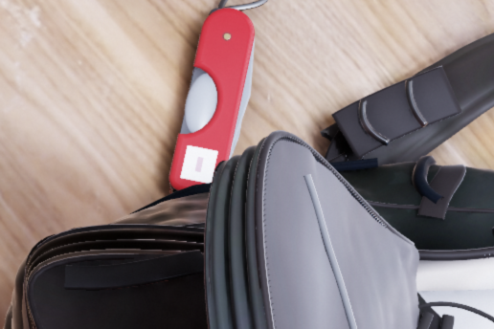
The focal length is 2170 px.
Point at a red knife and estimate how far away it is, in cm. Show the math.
Pixel: (218, 134)
Endpoints: (190, 82), (249, 95)
Size in the image = sqrt((249 - 190)^2 + (95 - 82)^2) = 60 px
Actual size ≈ 3.5 cm
Depth = focal length * actual size / size in the image = 2170 * 3.5 / 60 = 126.6 cm
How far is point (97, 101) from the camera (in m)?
1.250
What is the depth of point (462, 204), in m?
1.142
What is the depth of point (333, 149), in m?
1.223
